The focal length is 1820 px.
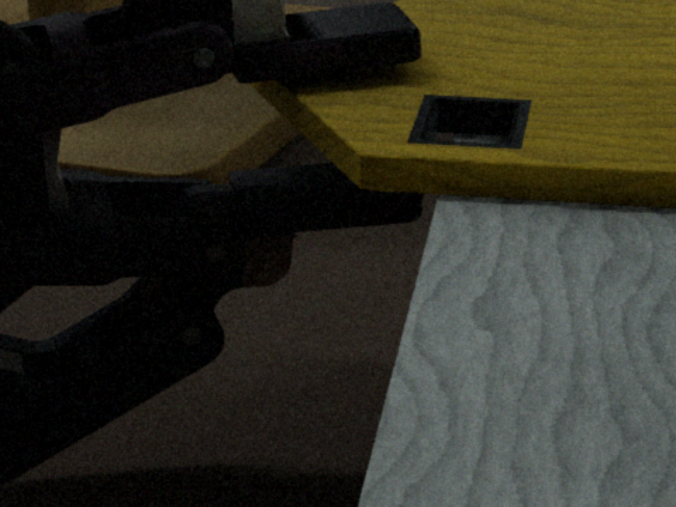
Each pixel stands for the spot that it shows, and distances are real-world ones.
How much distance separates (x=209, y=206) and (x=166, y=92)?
3.1cm

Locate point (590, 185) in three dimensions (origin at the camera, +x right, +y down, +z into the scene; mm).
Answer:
(45, -12, 323)

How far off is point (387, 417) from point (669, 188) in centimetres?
8.9

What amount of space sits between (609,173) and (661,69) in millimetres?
55

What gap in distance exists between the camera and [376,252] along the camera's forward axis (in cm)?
50.8

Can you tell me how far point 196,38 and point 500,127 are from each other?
0.201 feet

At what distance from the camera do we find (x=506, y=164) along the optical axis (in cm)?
32.4

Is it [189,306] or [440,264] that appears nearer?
[440,264]

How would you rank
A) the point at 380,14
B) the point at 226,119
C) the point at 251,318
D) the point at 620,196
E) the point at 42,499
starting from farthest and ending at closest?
1. the point at 226,119
2. the point at 251,318
3. the point at 42,499
4. the point at 380,14
5. the point at 620,196

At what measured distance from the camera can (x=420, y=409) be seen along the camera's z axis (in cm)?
25.9

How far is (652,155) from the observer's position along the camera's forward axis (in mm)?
327

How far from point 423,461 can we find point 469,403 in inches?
0.68

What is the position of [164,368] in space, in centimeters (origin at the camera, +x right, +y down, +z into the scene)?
(-3.6, 2.4, 37.4)

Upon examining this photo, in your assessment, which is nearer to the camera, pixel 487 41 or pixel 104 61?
pixel 104 61

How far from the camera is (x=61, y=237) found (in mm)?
353

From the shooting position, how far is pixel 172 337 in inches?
14.62

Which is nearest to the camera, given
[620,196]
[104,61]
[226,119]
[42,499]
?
[620,196]

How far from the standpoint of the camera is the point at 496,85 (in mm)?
361

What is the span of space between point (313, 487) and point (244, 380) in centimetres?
5.1

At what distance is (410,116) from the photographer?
346 mm

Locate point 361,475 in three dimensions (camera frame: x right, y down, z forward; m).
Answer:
(0.005, 0.049, 0.401)

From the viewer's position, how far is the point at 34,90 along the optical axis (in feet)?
1.114

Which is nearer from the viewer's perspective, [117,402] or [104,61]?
[104,61]
